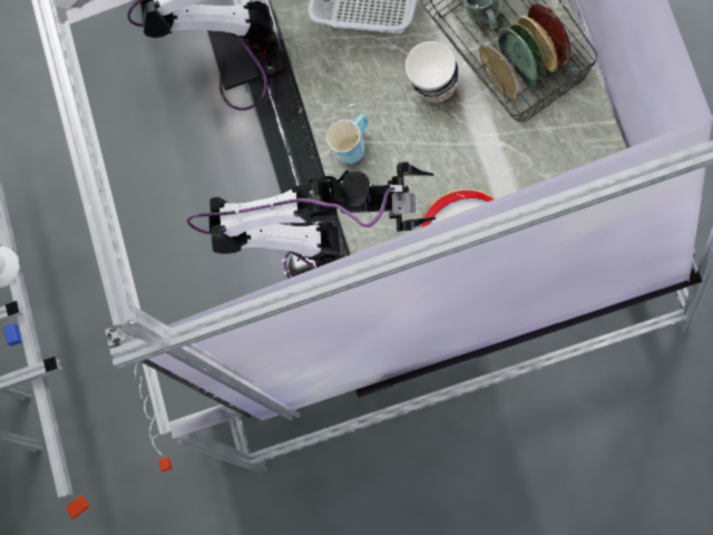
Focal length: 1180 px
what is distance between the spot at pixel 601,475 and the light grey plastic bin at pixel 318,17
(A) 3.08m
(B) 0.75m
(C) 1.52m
(C)
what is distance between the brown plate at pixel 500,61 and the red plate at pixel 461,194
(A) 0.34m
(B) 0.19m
(A)
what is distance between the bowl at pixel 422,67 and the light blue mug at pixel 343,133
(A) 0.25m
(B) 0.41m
(A)
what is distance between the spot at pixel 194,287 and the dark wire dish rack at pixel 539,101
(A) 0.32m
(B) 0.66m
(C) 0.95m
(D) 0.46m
(C)
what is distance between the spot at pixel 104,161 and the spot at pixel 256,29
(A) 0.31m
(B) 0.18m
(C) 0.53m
(C)
